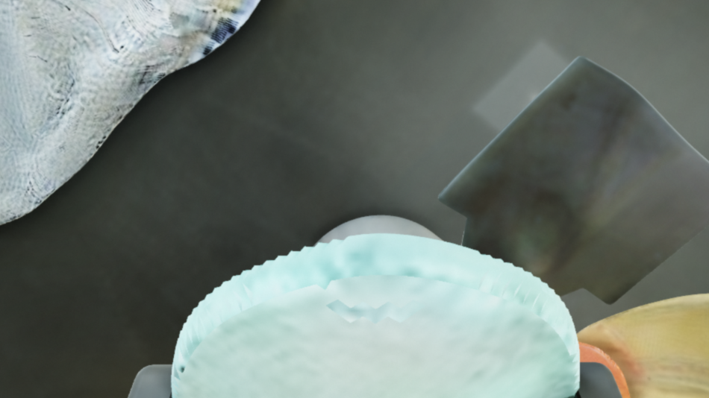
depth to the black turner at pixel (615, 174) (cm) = 21.8
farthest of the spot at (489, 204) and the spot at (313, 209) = spot at (313, 209)
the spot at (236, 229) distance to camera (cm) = 42.8
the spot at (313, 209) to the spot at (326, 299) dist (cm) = 36.7
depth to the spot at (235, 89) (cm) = 41.6
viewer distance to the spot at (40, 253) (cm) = 42.3
